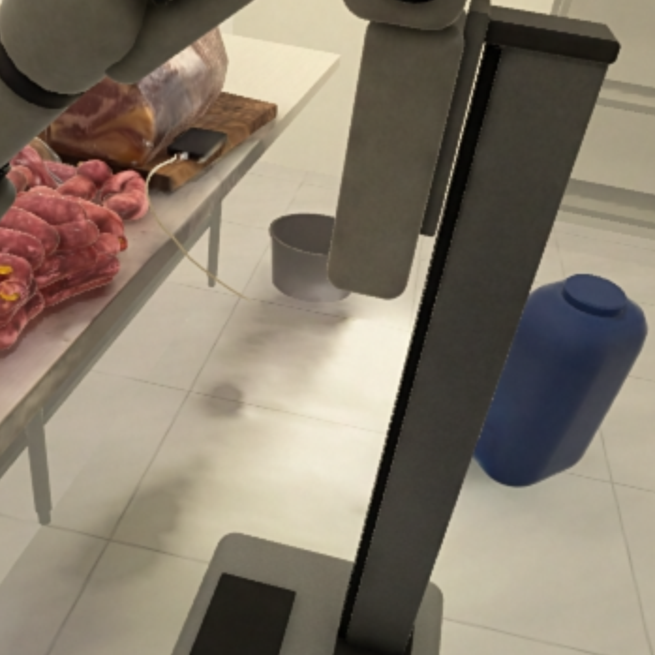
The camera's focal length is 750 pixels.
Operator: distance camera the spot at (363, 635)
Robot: Around 119.3 centimetres.
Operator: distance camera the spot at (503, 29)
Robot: Around 74.1 centimetres.
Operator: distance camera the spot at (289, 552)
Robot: Around 148.0 centimetres.
